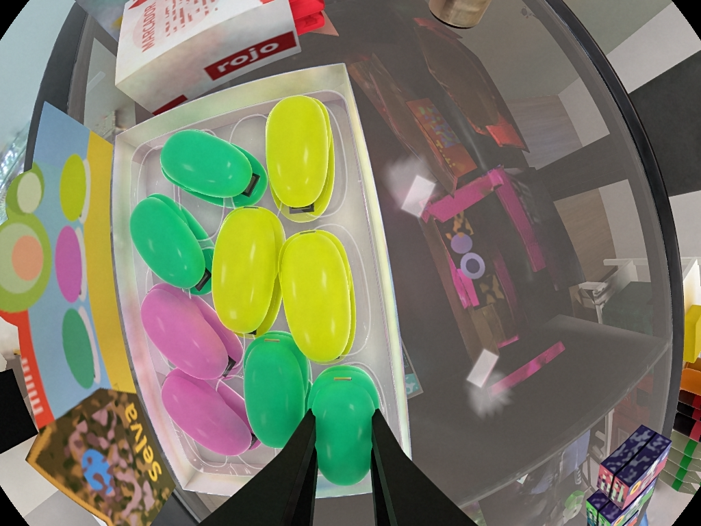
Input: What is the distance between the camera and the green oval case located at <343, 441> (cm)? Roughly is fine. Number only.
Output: 9
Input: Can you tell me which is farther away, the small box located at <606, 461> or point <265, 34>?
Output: small box located at <606, 461>
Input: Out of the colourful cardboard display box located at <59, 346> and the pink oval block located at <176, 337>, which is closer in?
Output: colourful cardboard display box
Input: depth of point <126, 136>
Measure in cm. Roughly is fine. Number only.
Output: 11
